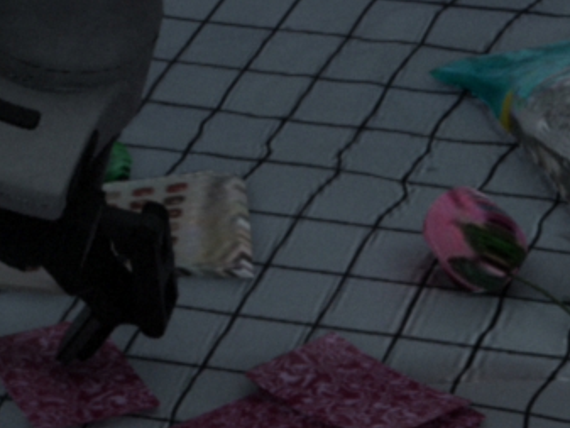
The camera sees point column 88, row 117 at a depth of 1.78 m.
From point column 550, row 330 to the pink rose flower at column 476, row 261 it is 0.05 m.
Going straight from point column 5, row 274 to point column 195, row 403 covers 0.15 m.
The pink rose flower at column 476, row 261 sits 1.97 m from the camera.
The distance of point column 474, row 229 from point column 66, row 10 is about 0.29 m.
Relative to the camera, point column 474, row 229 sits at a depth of 1.97 m.
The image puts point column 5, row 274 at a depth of 2.01 m.
